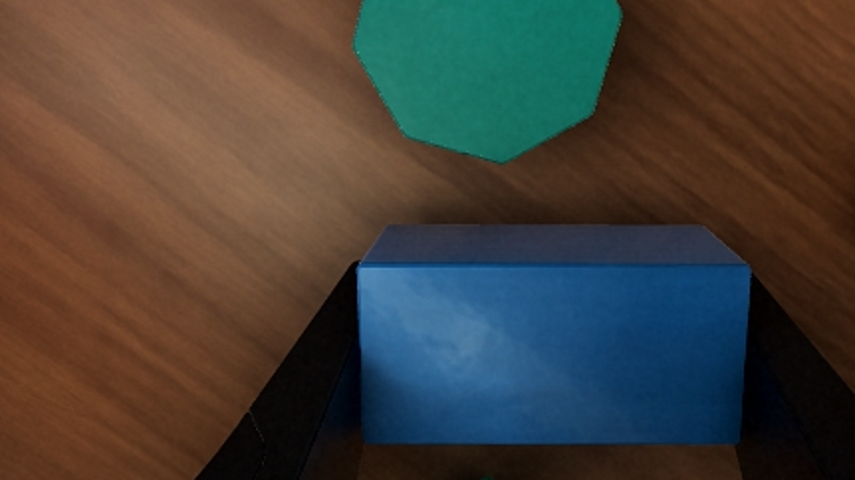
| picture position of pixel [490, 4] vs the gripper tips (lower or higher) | higher |
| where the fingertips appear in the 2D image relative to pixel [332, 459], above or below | above |
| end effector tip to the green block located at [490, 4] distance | 2 in |
